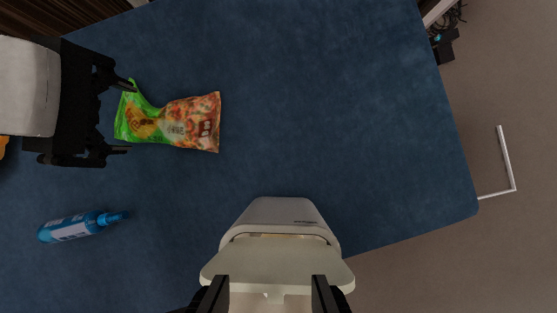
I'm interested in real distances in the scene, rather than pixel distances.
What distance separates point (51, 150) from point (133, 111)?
0.24m

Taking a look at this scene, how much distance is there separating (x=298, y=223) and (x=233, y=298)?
0.15 meters

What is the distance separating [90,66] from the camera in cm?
17.4

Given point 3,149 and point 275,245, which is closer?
point 275,245

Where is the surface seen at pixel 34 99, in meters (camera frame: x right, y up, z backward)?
(-0.164, 0.038, -0.132)

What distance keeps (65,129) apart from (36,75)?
4.5 cm

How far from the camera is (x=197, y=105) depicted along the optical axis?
365 mm

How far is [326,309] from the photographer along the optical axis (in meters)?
0.08

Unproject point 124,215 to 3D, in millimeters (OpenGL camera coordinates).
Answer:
(-295, -112, -377)

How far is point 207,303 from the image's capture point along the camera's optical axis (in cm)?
8.6

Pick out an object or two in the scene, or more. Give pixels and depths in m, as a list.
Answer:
- blue spray bottle [80,222]: 0.363 m

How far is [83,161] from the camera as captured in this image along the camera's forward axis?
0.24 m

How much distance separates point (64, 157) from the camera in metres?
0.22

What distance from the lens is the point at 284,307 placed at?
28.2 cm

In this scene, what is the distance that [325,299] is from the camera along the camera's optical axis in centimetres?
8.9

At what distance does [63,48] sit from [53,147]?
0.254 ft

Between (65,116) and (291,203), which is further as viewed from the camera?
(291,203)

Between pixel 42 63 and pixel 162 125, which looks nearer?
pixel 42 63
